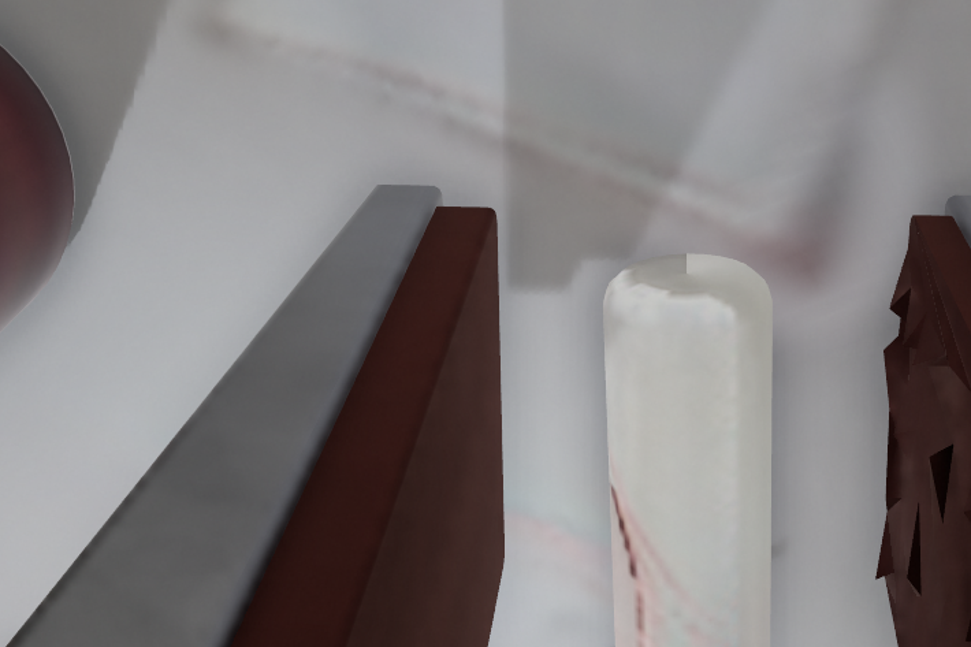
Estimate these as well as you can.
I'm the arm. In my wrist camera, how far is the surface at [612, 491] above or below where I'm pointing? -> Down 0.9 cm.
Exercise: find the lateral displacement from the fingertips to the surface at [12, 81]. -> Left 3.8 cm.
Give me the side offset to the surface at [617, 635], measured from the fingertips. -> Left 0.4 cm.
how far do I still have to push forward to be even with the surface at [612, 491] -> About 0.6 cm.
if the hand moves 2 cm straight ahead, does it still fall short of the surface at [12, 81] -> No.
To get my fingers lined up with the surface at [612, 491], which way and how far do I move sideways? -> Left 0.4 cm.
Which direction, up or down in its own view, must the hand go to point right at the surface at [12, 81]? -> Up.
Along the tool's up/down axis, how far is the surface at [617, 635] from the gripper's pointing line? -> Down 1.9 cm.
